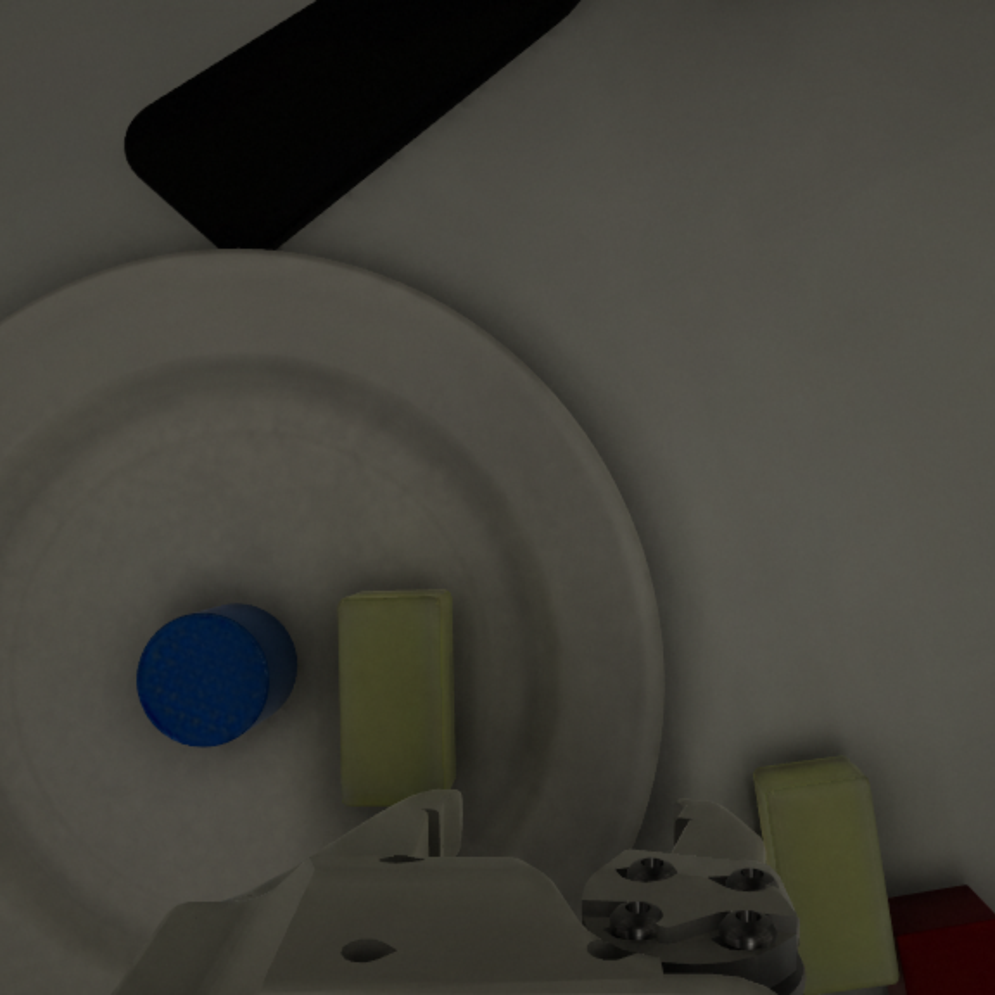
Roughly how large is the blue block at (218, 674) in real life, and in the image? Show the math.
True span ≈ 3.2 cm
Opposite edges: (139, 701), (295, 649)
Apparent span = sqrt((295 - 139)^2 + (701 - 649)^2) = 164 px
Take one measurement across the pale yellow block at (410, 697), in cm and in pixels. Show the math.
True span ≈ 2.4 cm
Opposite edges: (338, 699), (454, 696)
Apparent span = sqrt((454 - 338)^2 + (699 - 696)^2) = 116 px
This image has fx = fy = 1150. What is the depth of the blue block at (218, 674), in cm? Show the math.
Distance from the camera = focal length * true span / apparent span = 1150 * 3.2 / 164 = 22.4 cm
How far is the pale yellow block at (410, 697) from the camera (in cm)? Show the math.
Distance from the camera = focal length * true span / apparent span = 1150 * 2.4 / 116 = 23.8 cm
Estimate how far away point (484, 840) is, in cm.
24.0
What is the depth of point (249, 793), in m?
0.24
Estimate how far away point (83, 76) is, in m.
0.24
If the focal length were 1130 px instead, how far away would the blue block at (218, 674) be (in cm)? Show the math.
Distance from the camera = focal length * true span / apparent span = 1130 * 3.2 / 164 = 22.0 cm
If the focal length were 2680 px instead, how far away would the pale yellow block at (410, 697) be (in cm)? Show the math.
Distance from the camera = focal length * true span / apparent span = 2680 * 2.4 / 116 = 55.4 cm
